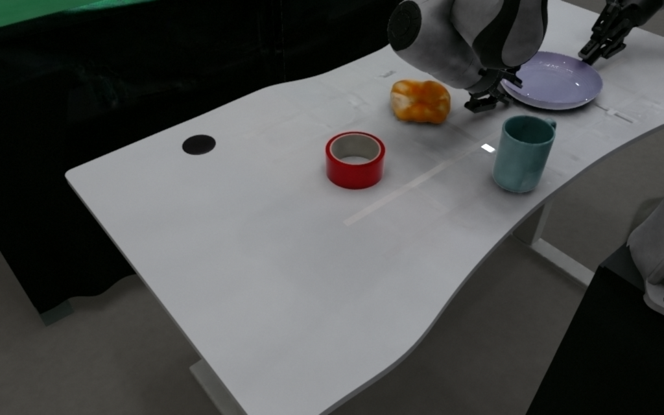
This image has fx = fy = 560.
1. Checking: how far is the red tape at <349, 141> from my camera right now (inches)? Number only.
36.3
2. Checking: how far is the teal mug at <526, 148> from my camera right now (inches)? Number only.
31.8
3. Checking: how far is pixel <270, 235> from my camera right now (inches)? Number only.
31.9
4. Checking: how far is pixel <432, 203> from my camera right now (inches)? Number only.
33.7
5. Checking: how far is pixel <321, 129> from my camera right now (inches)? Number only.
39.5
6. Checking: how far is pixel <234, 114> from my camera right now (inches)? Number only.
40.9
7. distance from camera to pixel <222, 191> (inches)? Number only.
34.7
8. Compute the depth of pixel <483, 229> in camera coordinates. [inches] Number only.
32.2
